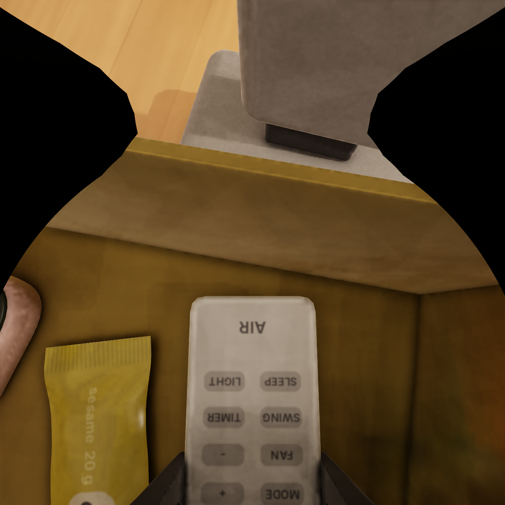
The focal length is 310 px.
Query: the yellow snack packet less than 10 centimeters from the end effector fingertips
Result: yes
